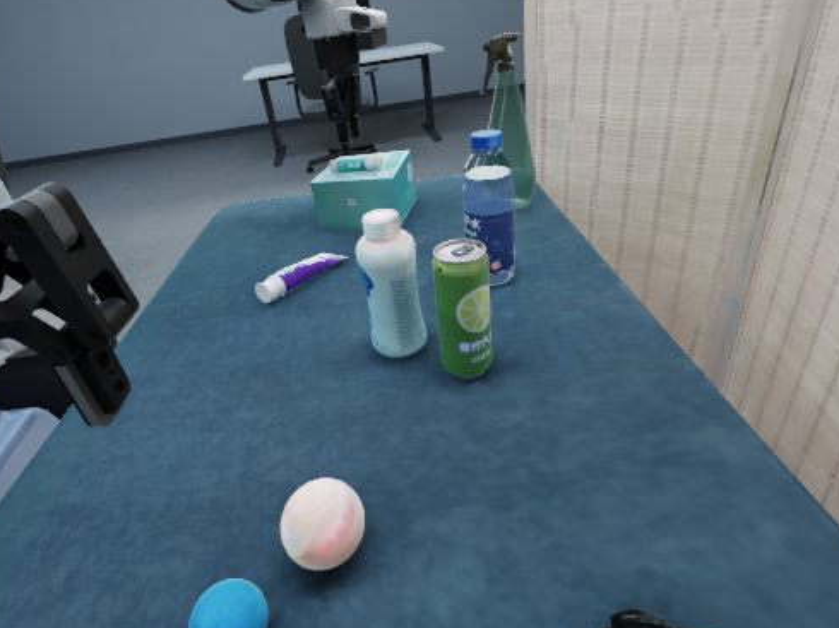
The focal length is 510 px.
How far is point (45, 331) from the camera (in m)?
0.193
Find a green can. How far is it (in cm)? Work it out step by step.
Pixel: (456, 329)
Opposite edges: (458, 239), (471, 376)
Size in pixels = √((471 − 458)² + (376 − 239)²) = 138 px
True size ≈ 14.7 cm
Depth = focal length × true size / size in pixels = 510 × 14.7 / 138 = 54.3 cm
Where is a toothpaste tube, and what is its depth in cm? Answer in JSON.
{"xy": [297, 272], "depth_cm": 78.0}
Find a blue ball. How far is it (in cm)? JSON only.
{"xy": [220, 618], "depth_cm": 32.2}
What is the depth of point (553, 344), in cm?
59.0
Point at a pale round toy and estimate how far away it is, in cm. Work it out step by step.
Pixel: (310, 527)
Opposite edges: (280, 523), (364, 523)
Size in pixels = 364 − 280 = 84 px
True size ≈ 6.1 cm
Depth = focal length × true size / size in pixels = 510 × 6.1 / 84 = 37.0 cm
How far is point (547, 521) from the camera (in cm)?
40.0
